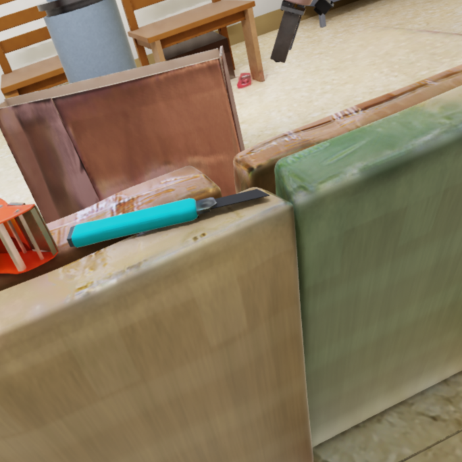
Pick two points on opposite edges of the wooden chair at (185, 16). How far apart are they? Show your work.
Real size ≈ 75.0 cm
Edge pixels: (127, 32), (248, 0)
Apparent size = sqrt((248 - 127)^2 + (32 - 0)^2) = 125 px
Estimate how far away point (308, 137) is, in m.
0.580
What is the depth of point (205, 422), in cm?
58.5
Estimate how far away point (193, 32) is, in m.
2.652
